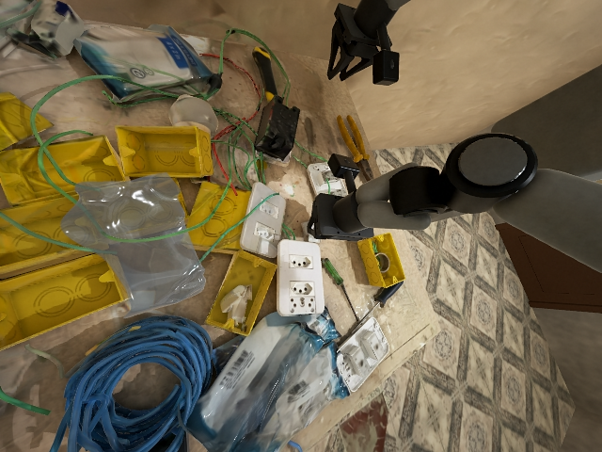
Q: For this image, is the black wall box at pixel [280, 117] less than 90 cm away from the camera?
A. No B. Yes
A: B. Yes
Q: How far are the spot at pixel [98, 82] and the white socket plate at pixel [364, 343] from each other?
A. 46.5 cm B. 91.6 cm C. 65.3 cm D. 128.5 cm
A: C. 65.3 cm
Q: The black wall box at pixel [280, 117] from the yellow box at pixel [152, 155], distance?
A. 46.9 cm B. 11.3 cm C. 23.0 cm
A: C. 23.0 cm
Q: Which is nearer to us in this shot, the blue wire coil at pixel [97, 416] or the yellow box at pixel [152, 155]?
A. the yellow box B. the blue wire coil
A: B. the blue wire coil
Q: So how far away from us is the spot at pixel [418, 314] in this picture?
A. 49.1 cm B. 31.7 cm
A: A. 49.1 cm
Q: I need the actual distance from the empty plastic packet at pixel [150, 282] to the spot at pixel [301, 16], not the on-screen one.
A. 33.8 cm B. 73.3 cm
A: B. 73.3 cm
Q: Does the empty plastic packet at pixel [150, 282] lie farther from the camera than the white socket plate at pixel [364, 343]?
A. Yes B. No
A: B. No
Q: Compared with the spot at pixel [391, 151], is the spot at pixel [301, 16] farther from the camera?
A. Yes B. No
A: B. No
